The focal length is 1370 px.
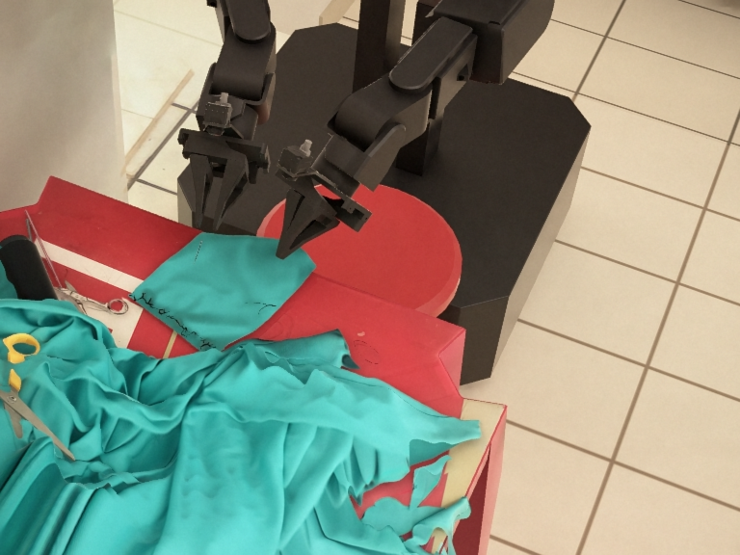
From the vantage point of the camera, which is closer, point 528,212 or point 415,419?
point 415,419

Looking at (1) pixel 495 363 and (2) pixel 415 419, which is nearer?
(2) pixel 415 419

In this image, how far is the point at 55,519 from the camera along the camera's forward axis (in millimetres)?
1212

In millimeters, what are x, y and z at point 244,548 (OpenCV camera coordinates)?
(-116, 250, 1263)

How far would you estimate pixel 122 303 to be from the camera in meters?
1.53

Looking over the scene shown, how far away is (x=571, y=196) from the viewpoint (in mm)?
2645

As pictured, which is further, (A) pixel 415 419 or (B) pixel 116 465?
(A) pixel 415 419

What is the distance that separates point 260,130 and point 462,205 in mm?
393

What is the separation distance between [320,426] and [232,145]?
0.37 metres

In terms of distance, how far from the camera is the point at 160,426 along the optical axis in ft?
4.52

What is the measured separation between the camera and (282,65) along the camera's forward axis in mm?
2590

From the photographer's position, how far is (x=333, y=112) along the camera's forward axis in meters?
1.53

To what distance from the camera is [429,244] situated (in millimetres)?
2013

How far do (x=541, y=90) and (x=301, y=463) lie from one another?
1.41m

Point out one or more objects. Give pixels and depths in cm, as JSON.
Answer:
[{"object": "silver scissors", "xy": [78, 297], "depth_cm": 153.1}, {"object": "teal fabric scraps", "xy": [425, 479], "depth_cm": 139.4}, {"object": "yellow handled scissors", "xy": [16, 406], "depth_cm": 131.8}]

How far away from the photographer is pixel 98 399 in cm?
135.5

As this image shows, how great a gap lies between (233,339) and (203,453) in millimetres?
170

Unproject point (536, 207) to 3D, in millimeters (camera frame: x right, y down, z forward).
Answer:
(288, -121, 2376)
